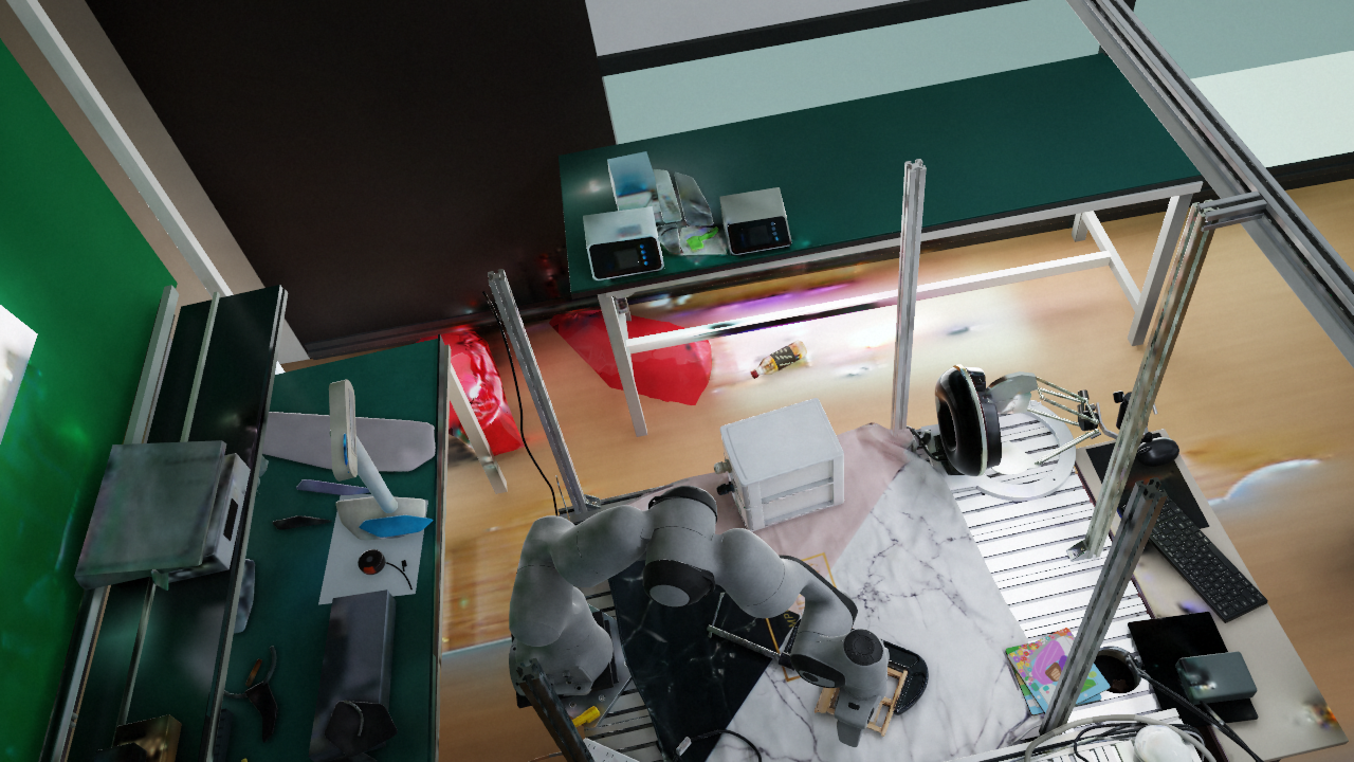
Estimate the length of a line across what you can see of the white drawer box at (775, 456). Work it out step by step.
Real span ≈ 26.0 cm
Opposite edges: (762, 413), (794, 517)
Span in pixels = sqrt((794 - 762)^2 + (517 - 413)^2) = 109 px
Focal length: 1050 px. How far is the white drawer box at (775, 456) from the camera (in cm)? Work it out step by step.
Distance from the camera = focal length * real span / span in pixels = 1050 * 26.0 / 109 = 250.5 cm
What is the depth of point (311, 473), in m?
2.708
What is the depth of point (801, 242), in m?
2.992
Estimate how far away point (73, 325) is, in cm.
229.9
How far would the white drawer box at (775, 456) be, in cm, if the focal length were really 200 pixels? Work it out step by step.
Distance from the camera = focal length * real span / span in pixels = 200 * 26.0 / 109 = 47.7 cm
